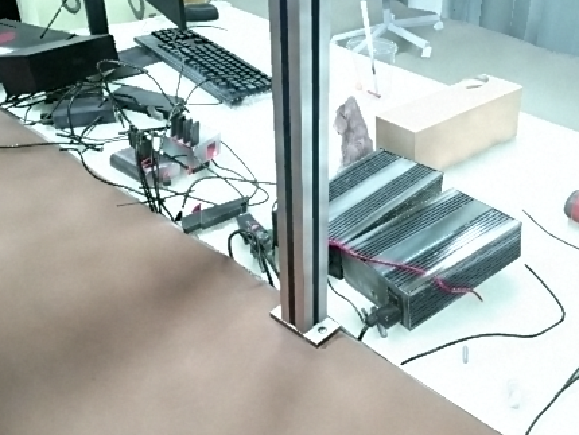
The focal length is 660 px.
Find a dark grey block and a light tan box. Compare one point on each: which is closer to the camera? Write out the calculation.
Dark grey block: pixel (217, 214), depth: about 94.6 cm
Light tan box: pixel (461, 117), depth: about 109.6 cm
Depths: 94.6 < 109.6
Closer: dark grey block
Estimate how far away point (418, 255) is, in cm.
81.0
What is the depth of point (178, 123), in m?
1.05
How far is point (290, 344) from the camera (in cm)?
75.5
